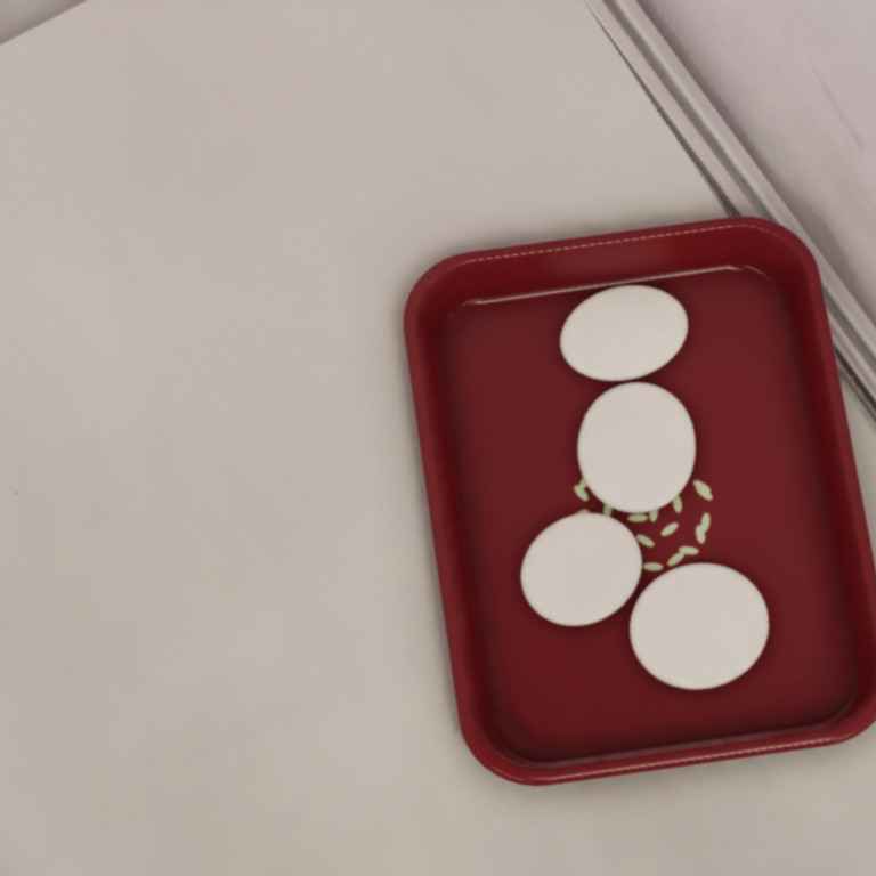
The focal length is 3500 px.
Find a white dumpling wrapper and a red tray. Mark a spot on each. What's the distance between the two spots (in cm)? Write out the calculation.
White dumpling wrapper: pixel (645, 432), depth ≈ 148.5 cm
Red tray: pixel (487, 350), depth ≈ 150.3 cm
Offset in the image plane ≈ 7.6 cm
Depth offset = 150.3 − 148.5 = 1.8 cm
Total distance = √(offset in the image plane² + depth offset²) = √(7.6² + 1.8²) = 7.8 cm
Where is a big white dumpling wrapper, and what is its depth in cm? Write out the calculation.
Pixel: (675, 639)
Edges: (629, 626), (768, 626)
Size in pixels = 768 − 629 = 139 px
Real size ≈ 5.8 cm
Depth = focal length × real size ÷ size in pixels = 3500 × 5.8 ÷ 139 = 146.0 cm
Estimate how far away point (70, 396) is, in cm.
149.7
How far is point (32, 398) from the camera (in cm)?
149.6
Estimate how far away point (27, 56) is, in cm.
155.5
